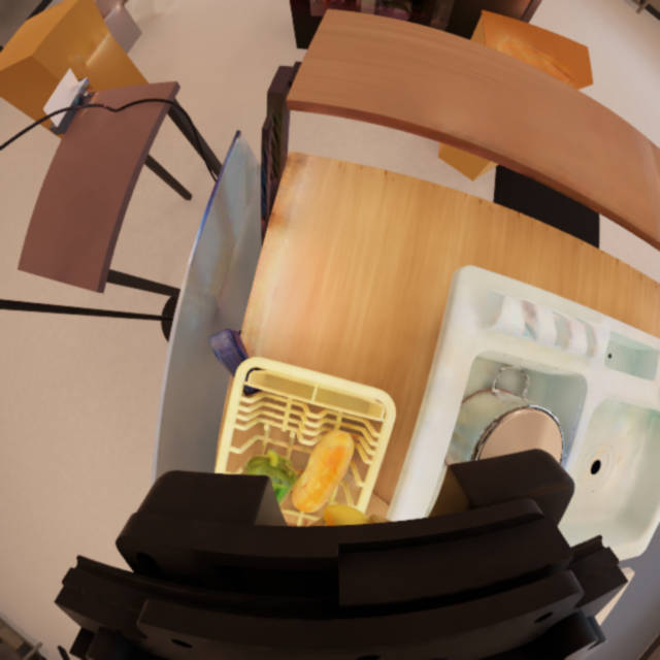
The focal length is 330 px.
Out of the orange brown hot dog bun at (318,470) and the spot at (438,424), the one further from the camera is the orange brown hot dog bun at (318,470).
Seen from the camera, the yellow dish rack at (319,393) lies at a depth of 11 inches.
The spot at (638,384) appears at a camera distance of 8 inches.
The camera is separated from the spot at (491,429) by 8 inches.
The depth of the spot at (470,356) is 9 inches.
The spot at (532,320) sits 8 inches from the camera.
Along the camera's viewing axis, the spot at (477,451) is 8 inches out.
